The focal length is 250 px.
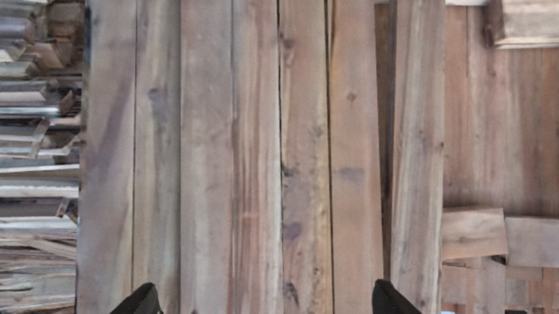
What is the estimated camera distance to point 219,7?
275 millimetres

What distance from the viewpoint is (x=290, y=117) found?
0.277 m

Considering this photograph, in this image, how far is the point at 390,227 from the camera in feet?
0.893

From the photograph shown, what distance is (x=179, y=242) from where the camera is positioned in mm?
266

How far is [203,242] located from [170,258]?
0.043m

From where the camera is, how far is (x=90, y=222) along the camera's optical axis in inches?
10.46

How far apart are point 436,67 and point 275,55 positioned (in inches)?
7.24

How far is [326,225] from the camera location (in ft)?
0.889

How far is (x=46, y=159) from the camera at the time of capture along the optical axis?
523mm

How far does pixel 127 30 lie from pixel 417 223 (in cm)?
39.0

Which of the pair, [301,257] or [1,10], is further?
[1,10]

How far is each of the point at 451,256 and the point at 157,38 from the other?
423 millimetres

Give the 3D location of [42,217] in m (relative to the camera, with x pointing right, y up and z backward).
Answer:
(-0.513, -0.131, -0.535)

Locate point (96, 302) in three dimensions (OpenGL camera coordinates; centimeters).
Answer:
(-19.3, -15.3, -26.1)

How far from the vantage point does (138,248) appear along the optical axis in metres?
0.265

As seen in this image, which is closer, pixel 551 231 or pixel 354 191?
pixel 354 191

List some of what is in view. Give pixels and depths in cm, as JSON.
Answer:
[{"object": "bundle slat", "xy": [200, 67], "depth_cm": 27.1}, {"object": "floor pile slat", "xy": [8, 191], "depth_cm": 52.3}, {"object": "cross slat", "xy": [468, 231], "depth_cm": 29.4}]
